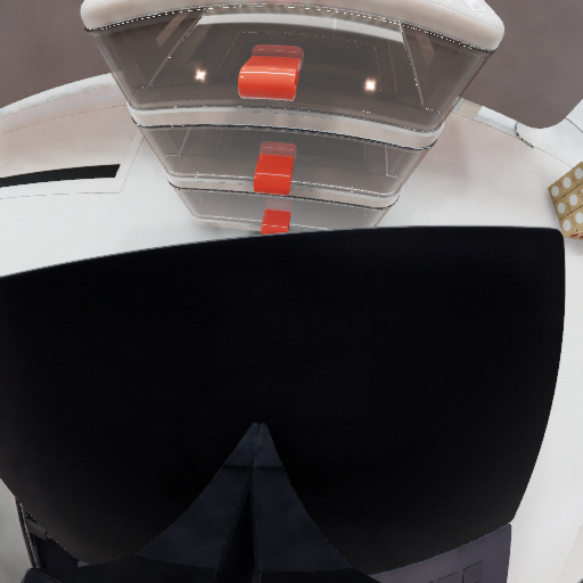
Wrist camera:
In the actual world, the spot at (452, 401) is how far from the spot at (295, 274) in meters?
About 0.079 meters
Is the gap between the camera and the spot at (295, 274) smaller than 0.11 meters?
Yes
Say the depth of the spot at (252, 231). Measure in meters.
About 0.196 meters
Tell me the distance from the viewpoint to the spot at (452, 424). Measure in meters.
About 0.100 meters
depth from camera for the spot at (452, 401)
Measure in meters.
About 0.098 meters
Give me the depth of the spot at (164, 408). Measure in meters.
About 0.090 meters
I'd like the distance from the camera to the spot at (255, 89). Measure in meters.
About 0.066 meters
